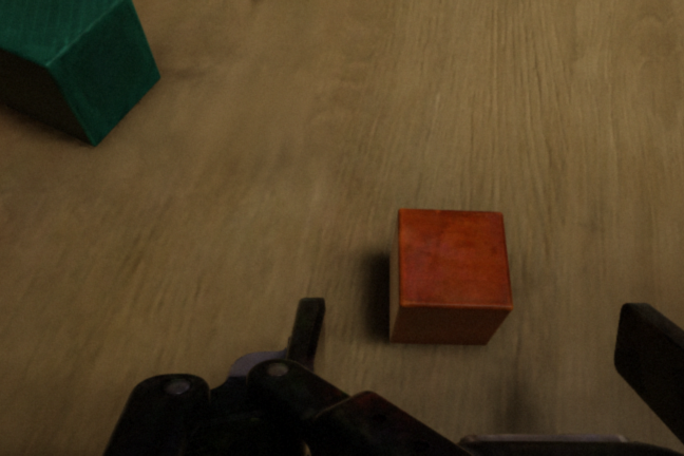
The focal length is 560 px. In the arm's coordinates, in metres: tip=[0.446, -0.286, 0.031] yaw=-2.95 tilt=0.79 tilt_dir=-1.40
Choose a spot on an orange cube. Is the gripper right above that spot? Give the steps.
Orange cube: at (469, 292)
Where the gripper would land: (439, 357)
Error right in the picture ≈ 0.004 m
Error up in the picture ≈ 0.010 m
Picture right, in the arm's axes = (cos(yaw), sin(yaw)) = (cos(-2.95), sin(-2.95)) = (-0.982, -0.190)
Picture up, in the arm's axes = (-sin(yaw), cos(yaw)) = (0.190, -0.982)
Move = error right · picture right + error up · picture up = 0.004 · (-0.982, -0.190) + 0.010 · (0.190, -0.982) = (-0.002, -0.011) m
Goal = tip + move = (0.446, -0.286) + (-0.002, -0.011) = (0.444, -0.297) m
Distance to move = √((-0.002)² + (-0.011)²) = 0.011 m
Lined up (within 0.02 m)? 0.011 < 0.02, so yes
